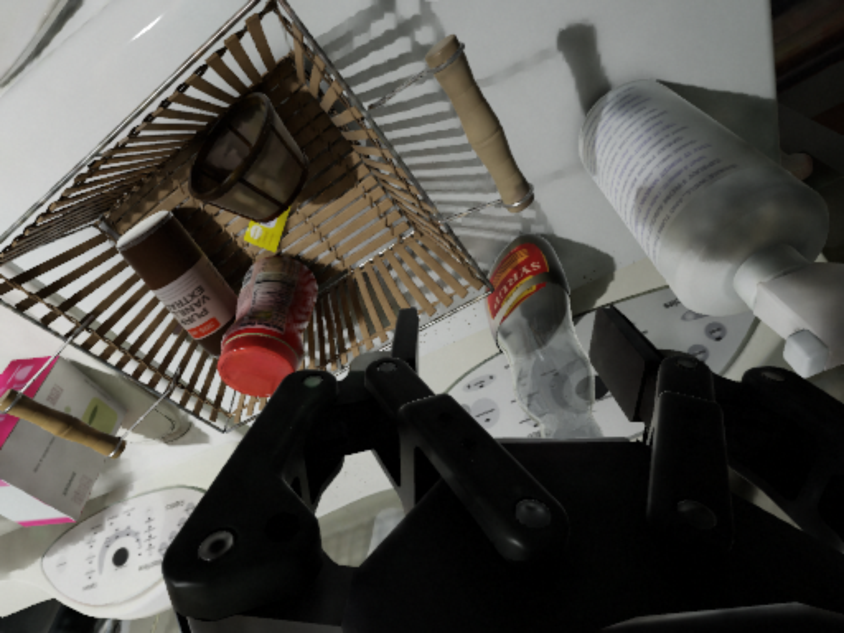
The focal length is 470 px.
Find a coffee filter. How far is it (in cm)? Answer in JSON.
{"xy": [272, 177], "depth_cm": 34.0}
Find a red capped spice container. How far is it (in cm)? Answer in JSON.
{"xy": [286, 312], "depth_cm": 41.2}
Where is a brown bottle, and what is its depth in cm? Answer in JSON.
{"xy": [190, 281], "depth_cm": 41.4}
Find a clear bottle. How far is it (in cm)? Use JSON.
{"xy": [546, 351], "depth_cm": 36.4}
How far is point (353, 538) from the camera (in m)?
0.911
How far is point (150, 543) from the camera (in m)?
0.668
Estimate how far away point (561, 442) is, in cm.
9.8
